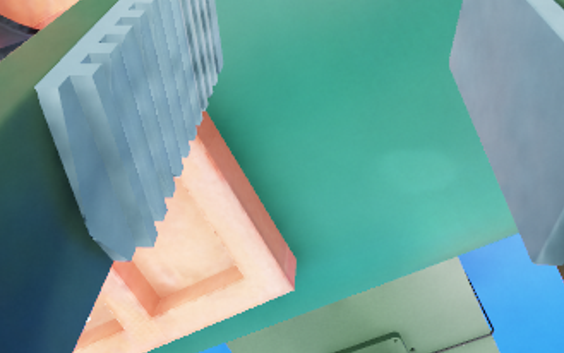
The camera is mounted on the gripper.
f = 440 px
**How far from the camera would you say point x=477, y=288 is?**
118 cm

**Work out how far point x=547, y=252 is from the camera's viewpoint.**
5 cm

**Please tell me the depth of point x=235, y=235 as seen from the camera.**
21 cm

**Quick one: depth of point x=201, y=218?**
23 cm

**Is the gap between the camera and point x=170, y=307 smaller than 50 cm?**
yes

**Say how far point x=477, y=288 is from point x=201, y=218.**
114 cm

